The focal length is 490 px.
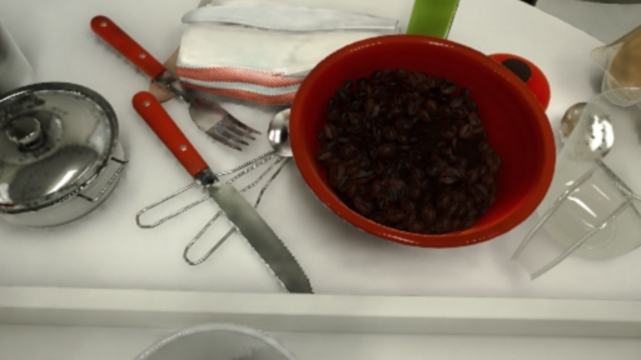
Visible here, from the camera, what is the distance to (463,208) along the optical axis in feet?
0.980

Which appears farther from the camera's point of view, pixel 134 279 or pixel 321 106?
pixel 321 106

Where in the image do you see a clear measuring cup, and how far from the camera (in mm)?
(610, 174), 334 mm

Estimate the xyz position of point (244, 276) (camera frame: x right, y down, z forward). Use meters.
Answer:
(-0.047, 0.060, 0.302)

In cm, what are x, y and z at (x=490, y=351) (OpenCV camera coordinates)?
(9.7, 9.8, 27.9)

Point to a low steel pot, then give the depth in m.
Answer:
(75, 210), 0.305 m

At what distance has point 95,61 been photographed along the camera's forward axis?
393 mm

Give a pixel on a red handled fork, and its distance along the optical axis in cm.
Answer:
(104, 28), 39.1 cm

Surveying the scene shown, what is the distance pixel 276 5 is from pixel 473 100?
193mm

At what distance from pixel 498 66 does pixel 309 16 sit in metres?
0.155

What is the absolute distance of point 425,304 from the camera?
266 mm

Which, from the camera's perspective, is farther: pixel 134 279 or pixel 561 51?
pixel 561 51

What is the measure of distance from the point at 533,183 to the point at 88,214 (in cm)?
27.7

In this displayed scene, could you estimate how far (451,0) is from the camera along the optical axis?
33.6cm

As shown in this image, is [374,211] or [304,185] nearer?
[374,211]

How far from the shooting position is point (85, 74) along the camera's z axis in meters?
0.385

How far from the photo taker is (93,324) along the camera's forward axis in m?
0.273

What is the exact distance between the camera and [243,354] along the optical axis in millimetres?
216

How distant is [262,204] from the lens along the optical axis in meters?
0.329

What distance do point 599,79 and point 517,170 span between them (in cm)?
16.3
